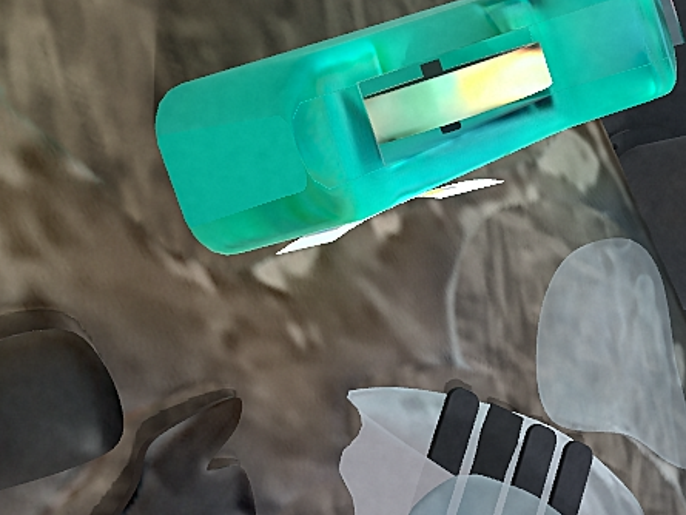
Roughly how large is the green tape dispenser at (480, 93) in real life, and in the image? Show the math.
True size: about 21.6 cm
Endpoints: (172, 187), (682, 33)
Size in pixels = sqrt((682 - 172)^2 + (187 - 33)^2) = 533 px
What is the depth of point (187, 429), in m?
0.492
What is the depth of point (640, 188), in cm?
113.8
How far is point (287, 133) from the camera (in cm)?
42.8
